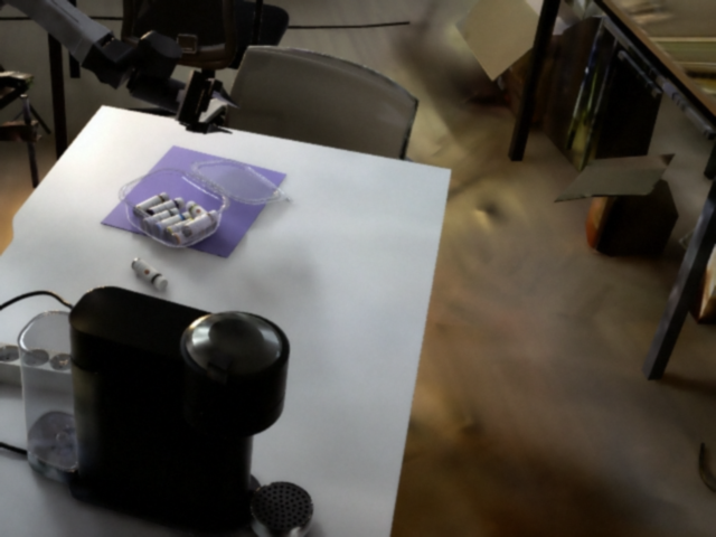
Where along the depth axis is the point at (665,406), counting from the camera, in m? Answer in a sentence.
That's 2.80 m.
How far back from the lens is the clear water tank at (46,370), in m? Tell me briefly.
Somewhere near 1.29 m.
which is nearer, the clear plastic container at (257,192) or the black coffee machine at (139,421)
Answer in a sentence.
The closer one is the black coffee machine.
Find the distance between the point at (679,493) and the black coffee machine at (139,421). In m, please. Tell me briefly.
Just about 1.70 m.
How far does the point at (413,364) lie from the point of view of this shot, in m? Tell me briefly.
Depth: 1.70 m.
